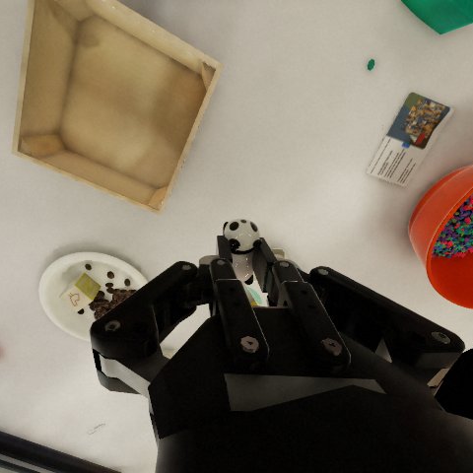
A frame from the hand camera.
Q: From the tips of the fingers, how far is it to the printed paper card @ (x=402, y=156) in centimetres?
A: 23.0 centimeters
Q: gripper has to go left to reach the letter block @ (x=72, y=297)? Return a boolean.
A: true
Q: So how far away from us is the white plate @ (x=68, y=319) in this picture in centimetres?
A: 33.8 centimeters
